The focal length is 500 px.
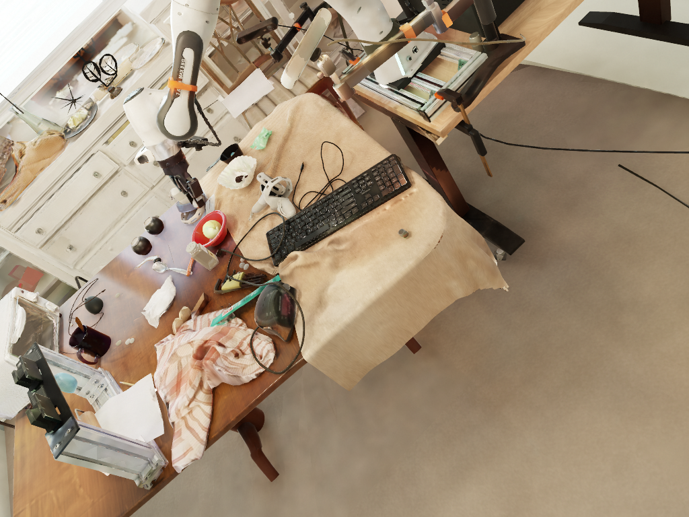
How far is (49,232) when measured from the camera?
2.744 meters

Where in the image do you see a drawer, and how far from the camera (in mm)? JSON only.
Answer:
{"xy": [73, 200], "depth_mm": 2735}

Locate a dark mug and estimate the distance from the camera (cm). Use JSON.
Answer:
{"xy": [101, 343], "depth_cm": 164.0}

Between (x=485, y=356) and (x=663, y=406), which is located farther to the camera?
(x=485, y=356)

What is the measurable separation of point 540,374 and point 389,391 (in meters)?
0.556

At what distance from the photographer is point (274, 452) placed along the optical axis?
204.6cm

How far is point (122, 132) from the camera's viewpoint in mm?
2665

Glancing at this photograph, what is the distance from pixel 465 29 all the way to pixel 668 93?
1000 millimetres

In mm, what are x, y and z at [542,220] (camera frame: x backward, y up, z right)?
(-1986, 151, 785)

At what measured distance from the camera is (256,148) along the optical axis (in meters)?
1.837

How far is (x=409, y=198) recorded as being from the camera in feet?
4.325

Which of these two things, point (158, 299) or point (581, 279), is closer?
point (158, 299)

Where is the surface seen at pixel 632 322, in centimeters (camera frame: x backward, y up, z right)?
(-161.9, -20.5, 92.9)

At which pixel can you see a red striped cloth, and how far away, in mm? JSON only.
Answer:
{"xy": [224, 353], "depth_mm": 1303}

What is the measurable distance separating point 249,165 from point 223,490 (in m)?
1.330

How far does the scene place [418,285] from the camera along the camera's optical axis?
1250mm

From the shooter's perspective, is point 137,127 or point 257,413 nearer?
point 137,127

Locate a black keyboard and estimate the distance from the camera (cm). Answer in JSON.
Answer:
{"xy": [330, 221], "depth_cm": 140.8}

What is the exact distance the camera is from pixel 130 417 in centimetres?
137.1

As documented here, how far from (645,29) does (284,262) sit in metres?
1.865

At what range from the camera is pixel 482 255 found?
4.203 feet

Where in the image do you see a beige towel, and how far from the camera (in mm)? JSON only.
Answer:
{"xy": [369, 262], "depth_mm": 1274}
